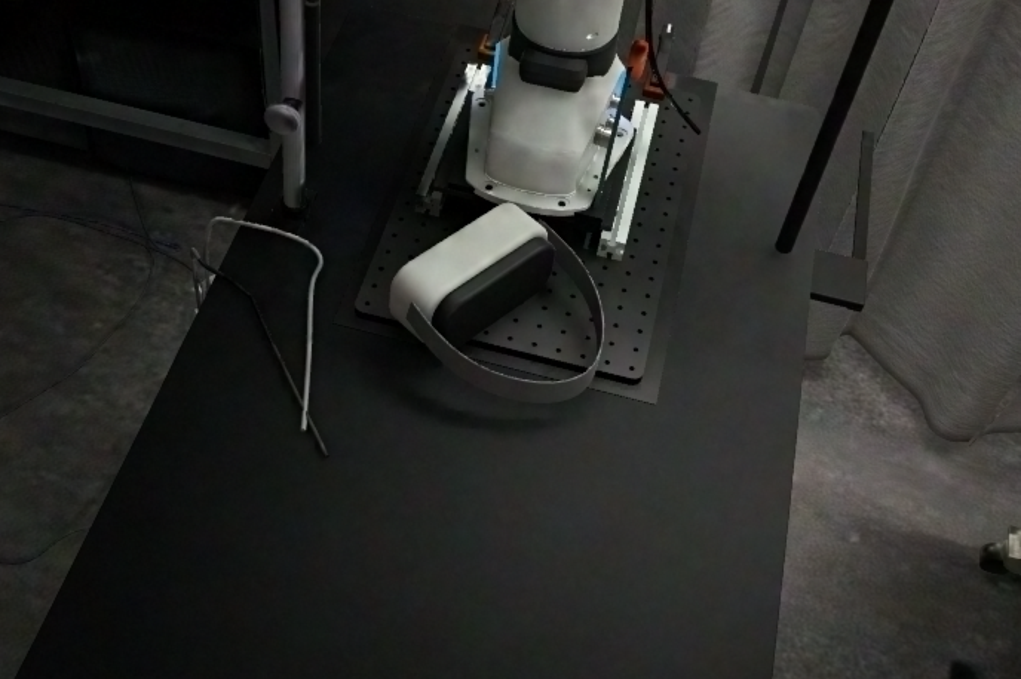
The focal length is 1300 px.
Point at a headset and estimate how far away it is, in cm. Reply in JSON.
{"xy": [445, 288], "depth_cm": 126.6}
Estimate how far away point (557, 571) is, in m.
1.183
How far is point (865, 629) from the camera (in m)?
2.311
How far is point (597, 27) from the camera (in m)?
1.321
